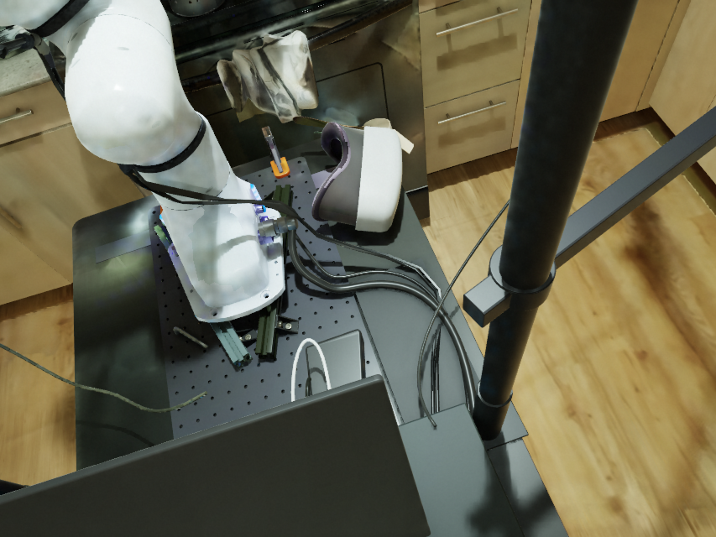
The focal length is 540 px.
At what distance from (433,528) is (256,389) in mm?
308

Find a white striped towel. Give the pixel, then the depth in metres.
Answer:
(263, 75), 1.028 metres

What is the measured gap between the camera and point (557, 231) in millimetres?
295

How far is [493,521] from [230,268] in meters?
0.448

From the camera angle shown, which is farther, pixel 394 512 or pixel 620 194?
pixel 394 512

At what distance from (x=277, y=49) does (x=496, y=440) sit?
0.797 meters

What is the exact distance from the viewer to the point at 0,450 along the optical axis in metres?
1.615

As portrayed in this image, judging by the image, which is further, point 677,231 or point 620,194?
point 677,231

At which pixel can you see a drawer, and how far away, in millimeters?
(488, 120), 1627 millimeters

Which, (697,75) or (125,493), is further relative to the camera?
(697,75)

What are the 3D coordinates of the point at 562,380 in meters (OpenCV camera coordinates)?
(0.558, 0.306, 1.496)

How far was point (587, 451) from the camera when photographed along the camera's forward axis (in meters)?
1.397

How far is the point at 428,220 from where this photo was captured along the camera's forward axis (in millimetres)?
1825

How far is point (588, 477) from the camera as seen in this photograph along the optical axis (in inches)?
53.82

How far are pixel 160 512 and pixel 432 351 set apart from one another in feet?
1.420

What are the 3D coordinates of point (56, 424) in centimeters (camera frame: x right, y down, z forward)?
(-94.2, 48.9, 163.4)

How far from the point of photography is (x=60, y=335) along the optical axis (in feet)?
5.907

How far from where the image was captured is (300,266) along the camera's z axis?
0.786 meters

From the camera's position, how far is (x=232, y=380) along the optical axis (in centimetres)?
77.3
